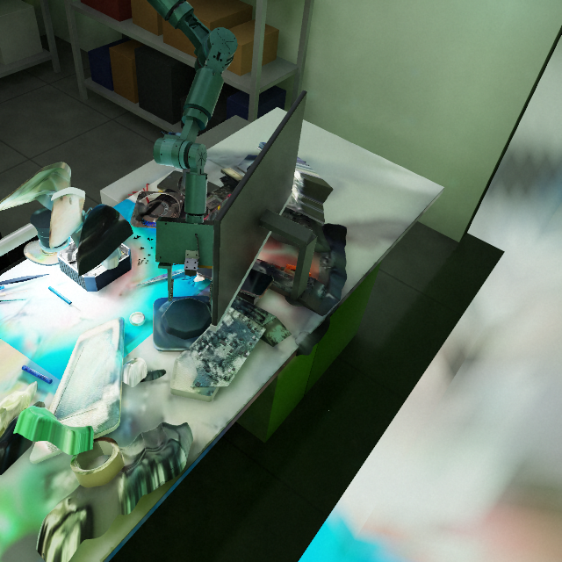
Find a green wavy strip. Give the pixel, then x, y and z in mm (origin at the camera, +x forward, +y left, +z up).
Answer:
[58, 433], at (914, 370, -253)

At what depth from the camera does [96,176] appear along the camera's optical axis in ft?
8.873

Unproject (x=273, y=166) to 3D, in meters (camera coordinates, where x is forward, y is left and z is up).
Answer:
(1.077, 0.015, 0.224)

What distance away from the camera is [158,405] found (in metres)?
1.035

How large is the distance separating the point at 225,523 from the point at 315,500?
0.290 m

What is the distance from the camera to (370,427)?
1.930 metres

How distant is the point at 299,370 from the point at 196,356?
2.265 feet

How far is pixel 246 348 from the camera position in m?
1.115

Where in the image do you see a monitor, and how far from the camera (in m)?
[243,237], 1.027 m

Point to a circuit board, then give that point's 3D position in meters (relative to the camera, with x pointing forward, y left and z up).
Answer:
(220,369), at (1.074, 0.117, -0.172)

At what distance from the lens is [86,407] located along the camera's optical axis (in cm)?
100.0

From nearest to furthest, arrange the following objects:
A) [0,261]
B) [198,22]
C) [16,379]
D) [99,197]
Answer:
[16,379] → [198,22] → [0,261] → [99,197]

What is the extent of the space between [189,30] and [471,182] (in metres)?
1.640

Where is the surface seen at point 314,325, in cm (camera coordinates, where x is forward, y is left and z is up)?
(120.9, -7.4, -9.7)

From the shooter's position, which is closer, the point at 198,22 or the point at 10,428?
the point at 10,428

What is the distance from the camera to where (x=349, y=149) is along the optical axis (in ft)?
5.577

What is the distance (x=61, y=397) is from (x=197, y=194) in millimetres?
461

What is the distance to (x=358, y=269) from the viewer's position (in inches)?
52.93

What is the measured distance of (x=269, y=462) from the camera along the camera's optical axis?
5.912ft

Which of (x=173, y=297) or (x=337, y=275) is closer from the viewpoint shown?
(x=173, y=297)
